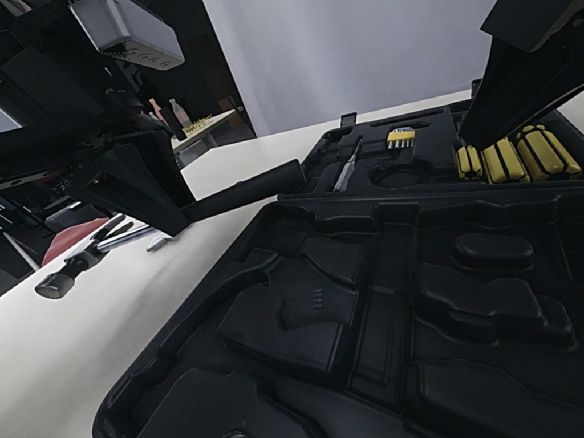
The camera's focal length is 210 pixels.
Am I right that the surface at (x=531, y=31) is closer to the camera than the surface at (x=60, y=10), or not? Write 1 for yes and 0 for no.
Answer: 1
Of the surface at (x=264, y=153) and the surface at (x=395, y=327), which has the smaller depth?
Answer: The surface at (x=395, y=327)
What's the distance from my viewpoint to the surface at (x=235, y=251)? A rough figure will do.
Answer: 20 centimetres
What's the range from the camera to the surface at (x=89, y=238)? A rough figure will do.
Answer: 22 centimetres
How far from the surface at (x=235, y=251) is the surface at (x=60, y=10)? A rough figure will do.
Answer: 18 centimetres
